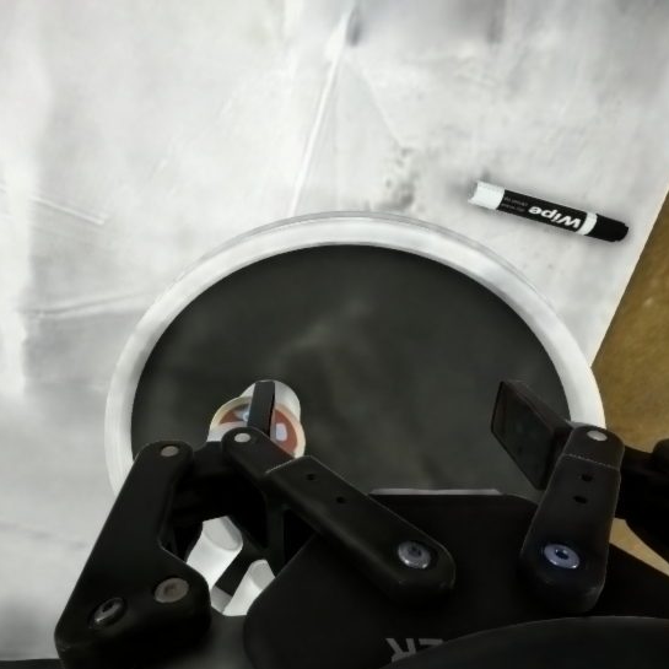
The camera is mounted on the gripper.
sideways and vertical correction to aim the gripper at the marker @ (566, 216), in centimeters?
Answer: 18.2 centimeters to the right; 5.1 centimeters up
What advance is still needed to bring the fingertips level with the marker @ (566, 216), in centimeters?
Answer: ~22.3 centimeters
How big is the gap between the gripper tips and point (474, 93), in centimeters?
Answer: ~30.8 centimeters
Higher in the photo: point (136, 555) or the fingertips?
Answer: the fingertips
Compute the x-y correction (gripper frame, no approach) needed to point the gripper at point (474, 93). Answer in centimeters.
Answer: 10.4 centimeters to the right; 13.9 centimeters up
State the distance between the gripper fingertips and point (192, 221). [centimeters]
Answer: ~30.3 centimeters
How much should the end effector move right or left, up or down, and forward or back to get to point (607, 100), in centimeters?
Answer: 20.2 centimeters to the right; 13.3 centimeters up; 24.4 centimeters forward
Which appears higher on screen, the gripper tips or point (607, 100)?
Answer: point (607, 100)
